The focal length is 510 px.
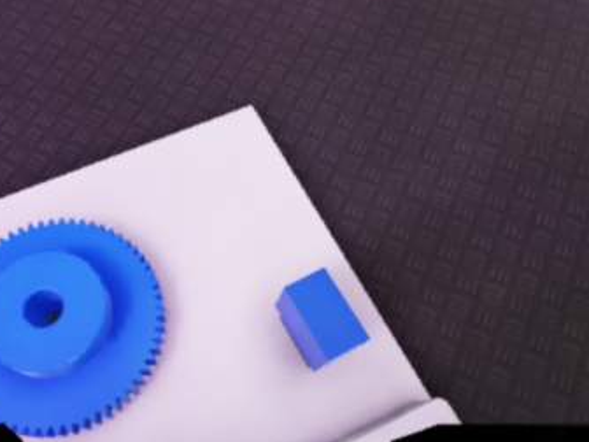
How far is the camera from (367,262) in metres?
0.175

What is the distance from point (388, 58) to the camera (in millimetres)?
216

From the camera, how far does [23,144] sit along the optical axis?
0.171m

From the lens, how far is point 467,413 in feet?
0.526

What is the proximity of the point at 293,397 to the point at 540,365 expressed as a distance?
78 millimetres

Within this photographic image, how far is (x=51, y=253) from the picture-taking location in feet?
0.426

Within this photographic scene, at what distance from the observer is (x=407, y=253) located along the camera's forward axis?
180 millimetres

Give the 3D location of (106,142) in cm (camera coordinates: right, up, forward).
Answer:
(-7.1, 2.9, 17.7)

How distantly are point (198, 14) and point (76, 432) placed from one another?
0.549 ft

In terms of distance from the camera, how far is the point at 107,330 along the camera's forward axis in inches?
5.19

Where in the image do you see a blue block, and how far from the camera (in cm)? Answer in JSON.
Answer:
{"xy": [314, 327], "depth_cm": 12.8}

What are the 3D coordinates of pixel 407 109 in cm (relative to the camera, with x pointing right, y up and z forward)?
(3.9, 4.2, 20.6)

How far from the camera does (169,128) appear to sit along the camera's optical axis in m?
0.184

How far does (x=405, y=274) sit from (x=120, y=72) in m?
0.130
